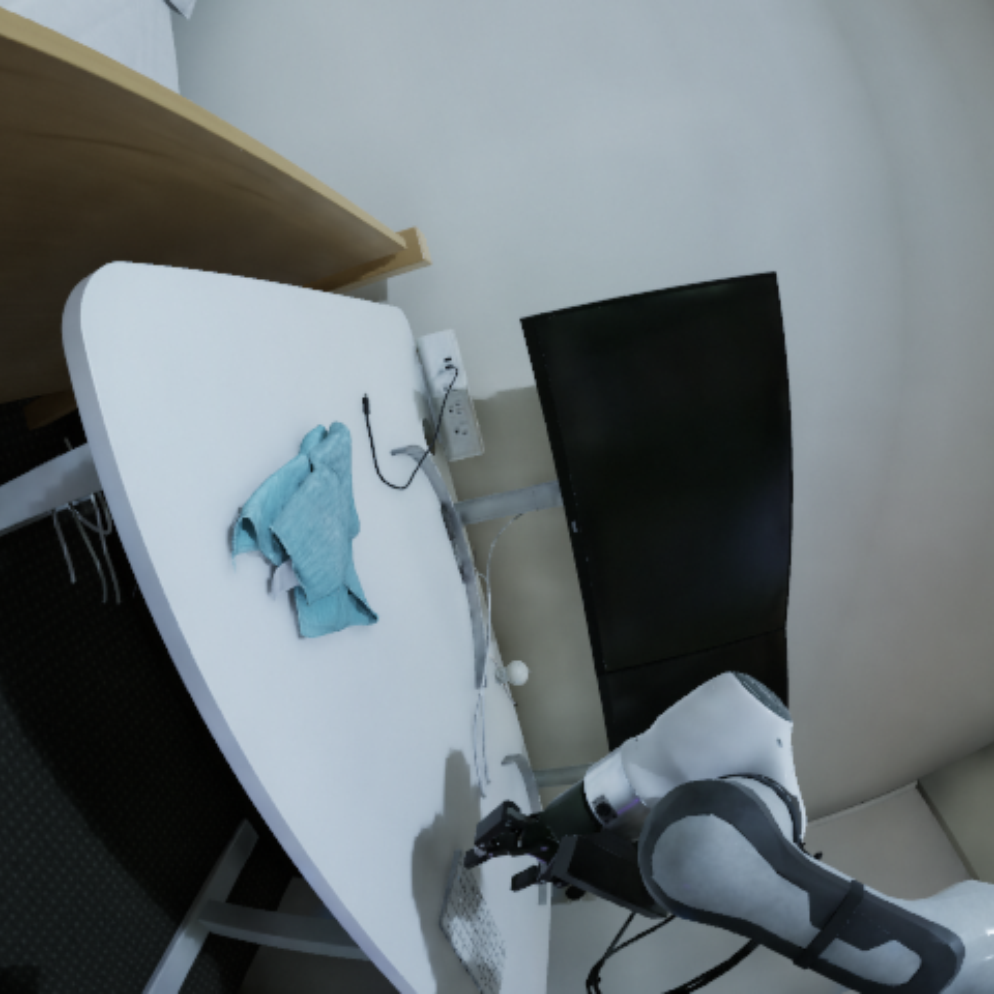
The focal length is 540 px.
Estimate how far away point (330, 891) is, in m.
0.311
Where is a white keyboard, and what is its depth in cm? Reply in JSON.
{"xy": [460, 914], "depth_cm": 49.7}
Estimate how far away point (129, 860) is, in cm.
91.8
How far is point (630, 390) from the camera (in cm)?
68.3
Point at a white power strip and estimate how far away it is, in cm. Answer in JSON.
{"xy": [464, 423], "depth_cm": 90.5}
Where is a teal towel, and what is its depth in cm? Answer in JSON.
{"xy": [288, 524], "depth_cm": 35.4}
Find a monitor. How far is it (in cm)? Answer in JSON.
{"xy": [655, 500], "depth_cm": 74.6}
